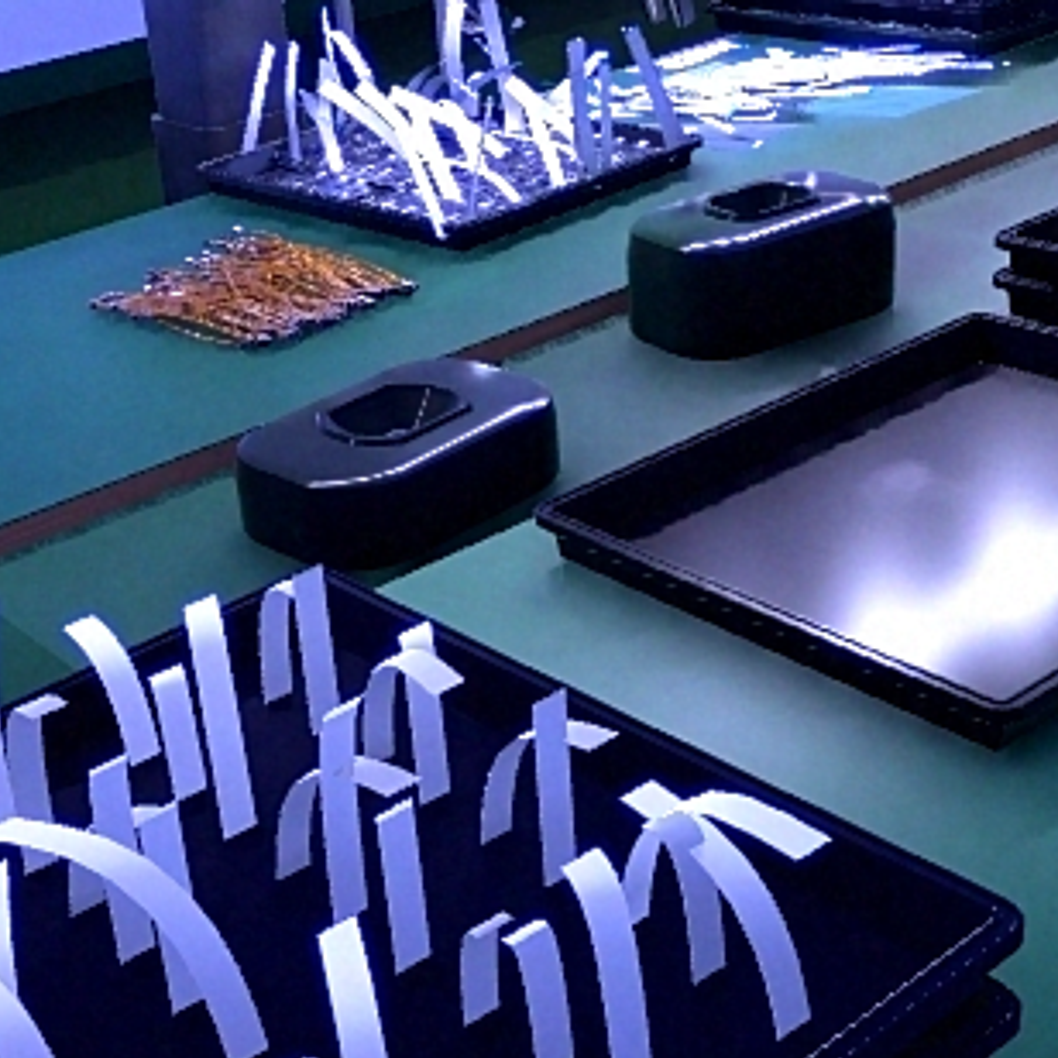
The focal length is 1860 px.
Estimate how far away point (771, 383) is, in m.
1.383
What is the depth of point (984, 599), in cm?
101.5
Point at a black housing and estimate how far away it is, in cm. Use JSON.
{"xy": [389, 475], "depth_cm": 117.0}
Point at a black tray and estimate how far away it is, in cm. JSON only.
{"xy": [221, 173], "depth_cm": 191.4}
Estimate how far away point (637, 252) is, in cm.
145.6
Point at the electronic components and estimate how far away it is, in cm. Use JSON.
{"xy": [530, 166], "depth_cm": 183.2}
